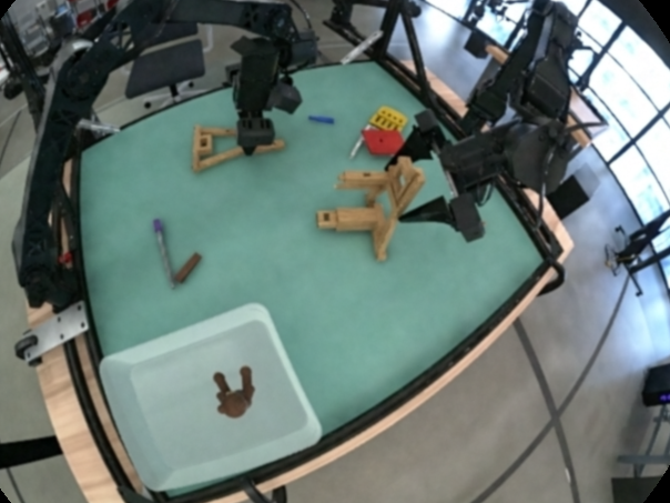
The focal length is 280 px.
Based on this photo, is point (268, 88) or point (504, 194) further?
point (504, 194)

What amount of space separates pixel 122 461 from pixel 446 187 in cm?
77.7

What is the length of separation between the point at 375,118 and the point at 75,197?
669 millimetres

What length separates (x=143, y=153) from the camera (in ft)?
1.495

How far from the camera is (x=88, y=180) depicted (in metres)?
0.411

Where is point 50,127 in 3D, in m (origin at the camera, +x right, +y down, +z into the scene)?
(-0.282, -0.126, 0.150)

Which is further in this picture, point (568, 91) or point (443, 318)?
point (443, 318)

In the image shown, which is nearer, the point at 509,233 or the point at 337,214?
the point at 337,214

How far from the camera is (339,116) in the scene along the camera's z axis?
57.3cm

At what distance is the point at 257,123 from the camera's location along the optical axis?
0.387 metres

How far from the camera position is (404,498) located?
933 mm

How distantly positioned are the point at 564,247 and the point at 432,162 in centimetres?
43.1

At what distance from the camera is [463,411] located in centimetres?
114.9

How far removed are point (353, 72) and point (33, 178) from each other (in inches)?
29.71

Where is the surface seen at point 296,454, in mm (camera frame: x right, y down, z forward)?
(-48, 267, 294)

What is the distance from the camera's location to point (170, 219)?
41.3 centimetres

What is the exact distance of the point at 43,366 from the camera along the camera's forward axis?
0.854 feet
